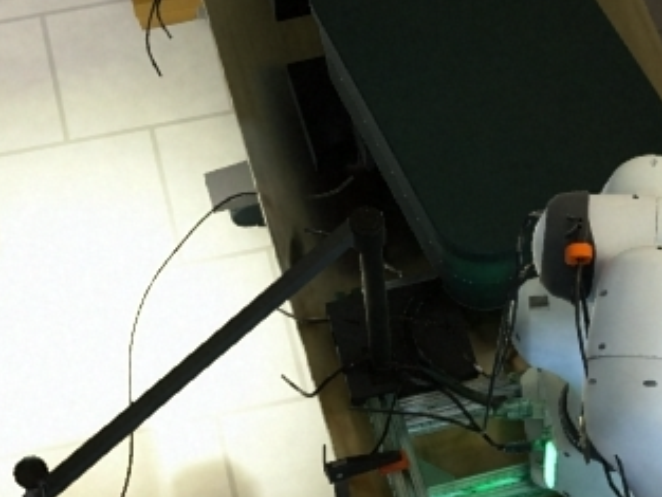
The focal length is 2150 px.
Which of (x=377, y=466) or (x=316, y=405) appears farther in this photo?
(x=316, y=405)

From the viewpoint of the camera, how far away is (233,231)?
3828mm

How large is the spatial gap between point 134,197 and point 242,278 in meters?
0.265

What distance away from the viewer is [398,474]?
8.634 ft

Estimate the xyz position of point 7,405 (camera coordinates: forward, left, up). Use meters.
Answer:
(3.651, 0.549, -0.265)

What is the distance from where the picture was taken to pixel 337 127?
2921 mm

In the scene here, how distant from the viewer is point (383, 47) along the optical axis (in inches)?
109.16

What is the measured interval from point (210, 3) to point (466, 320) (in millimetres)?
643

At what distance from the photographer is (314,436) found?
3599 mm

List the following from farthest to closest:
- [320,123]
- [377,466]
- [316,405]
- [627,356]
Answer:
[316,405] → [320,123] → [377,466] → [627,356]

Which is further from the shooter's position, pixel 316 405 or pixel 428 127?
pixel 316 405

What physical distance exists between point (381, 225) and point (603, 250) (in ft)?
1.695

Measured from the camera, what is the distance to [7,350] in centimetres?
371.0

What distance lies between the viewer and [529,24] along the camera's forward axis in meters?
2.785

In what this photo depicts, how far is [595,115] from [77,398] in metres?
1.292

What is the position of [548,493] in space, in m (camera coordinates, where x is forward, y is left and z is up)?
(2.636, -0.267, -0.301)

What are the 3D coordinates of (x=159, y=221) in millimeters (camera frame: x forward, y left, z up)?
(3846, 306, 49)

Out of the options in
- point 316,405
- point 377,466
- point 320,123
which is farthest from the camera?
point 316,405

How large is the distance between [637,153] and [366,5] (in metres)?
0.416

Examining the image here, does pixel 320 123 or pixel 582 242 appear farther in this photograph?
pixel 320 123

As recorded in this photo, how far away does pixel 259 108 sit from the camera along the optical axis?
2991 millimetres

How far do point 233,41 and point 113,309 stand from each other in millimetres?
833

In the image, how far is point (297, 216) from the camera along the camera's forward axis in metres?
2.890
